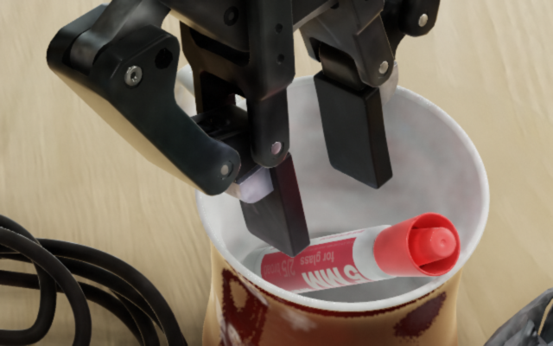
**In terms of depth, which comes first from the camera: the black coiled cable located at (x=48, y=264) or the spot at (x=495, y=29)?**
black coiled cable located at (x=48, y=264)

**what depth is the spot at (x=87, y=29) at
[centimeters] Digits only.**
36.0

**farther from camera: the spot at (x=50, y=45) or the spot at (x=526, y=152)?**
spot at (x=526, y=152)

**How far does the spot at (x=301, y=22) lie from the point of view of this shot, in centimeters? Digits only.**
39.1

